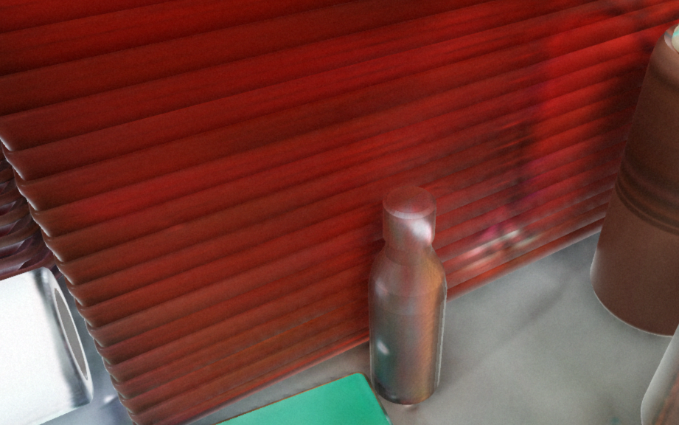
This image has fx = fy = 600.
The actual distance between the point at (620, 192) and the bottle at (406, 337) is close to 128 mm.
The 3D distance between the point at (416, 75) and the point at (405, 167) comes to 40 mm.
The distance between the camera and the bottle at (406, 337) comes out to 246 mm.
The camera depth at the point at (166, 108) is 182 mm.
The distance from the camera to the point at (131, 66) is 170 mm.
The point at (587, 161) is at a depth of 305 mm.
